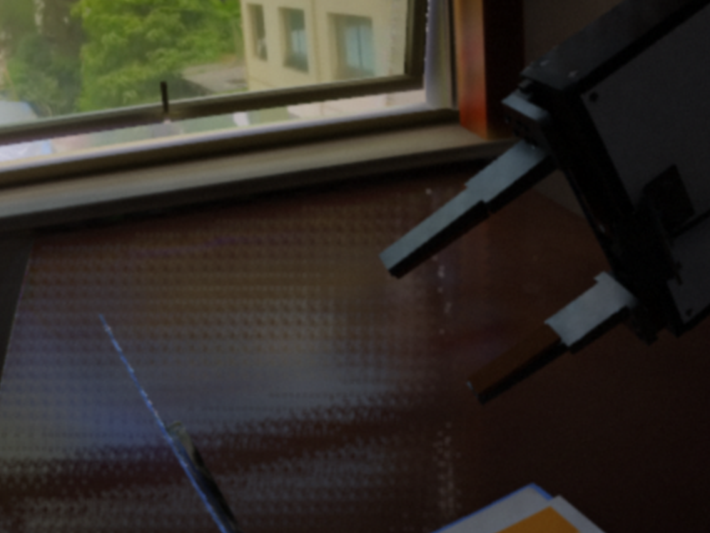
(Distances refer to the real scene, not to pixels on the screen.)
Question: Distance between the point at (65, 264) and the point at (557, 111) please
Answer: The distance is about 0.914m.

Question: How much extra depth does the point at (446, 197) have over the point at (306, 268)?
Answer: Roughly 0.215m.

Question: Between the point at (306, 268) and the point at (446, 197), how far is it?
Answer: It comes to 0.322m.

Question: whats closer to the camera the point at (679, 186) or the point at (144, 243)
Answer: Looks like the point at (679, 186).

Question: Judging from the image, how far is the point at (144, 243) from the point at (679, 186)?
Answer: I'd say 0.938m.

